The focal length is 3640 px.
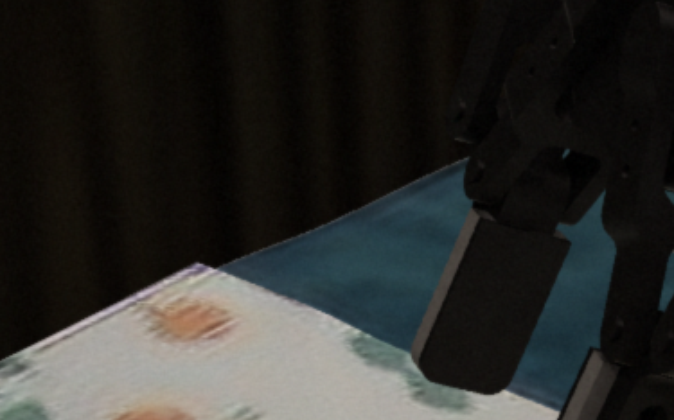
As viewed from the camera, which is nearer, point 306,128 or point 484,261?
point 484,261

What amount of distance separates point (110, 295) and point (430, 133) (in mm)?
129

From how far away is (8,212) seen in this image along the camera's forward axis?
1158 mm

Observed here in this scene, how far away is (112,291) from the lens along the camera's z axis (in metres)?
1.190

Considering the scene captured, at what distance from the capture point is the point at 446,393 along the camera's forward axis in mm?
1025

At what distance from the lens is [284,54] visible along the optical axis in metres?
1.194

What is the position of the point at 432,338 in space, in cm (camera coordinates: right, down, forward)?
(2.0, 2.7, 76.0)

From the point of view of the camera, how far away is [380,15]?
1.210 metres

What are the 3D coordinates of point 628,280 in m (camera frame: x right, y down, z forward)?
(0.056, 0.014, 0.694)

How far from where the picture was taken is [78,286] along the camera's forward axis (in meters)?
1.182

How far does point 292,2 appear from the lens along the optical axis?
118.9cm

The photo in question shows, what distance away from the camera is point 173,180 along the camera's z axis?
3.895 feet

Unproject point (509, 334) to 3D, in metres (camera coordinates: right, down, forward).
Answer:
(0.036, 0.026, 0.766)

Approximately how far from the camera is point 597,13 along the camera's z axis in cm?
71.7

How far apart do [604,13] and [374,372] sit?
1.101ft

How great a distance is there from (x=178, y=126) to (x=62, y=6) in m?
0.065

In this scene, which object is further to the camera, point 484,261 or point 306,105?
point 306,105

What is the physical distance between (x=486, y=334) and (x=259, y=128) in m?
0.441

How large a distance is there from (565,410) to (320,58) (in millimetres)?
508

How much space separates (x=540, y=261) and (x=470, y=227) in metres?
0.017

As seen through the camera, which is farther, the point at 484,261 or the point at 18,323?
the point at 18,323
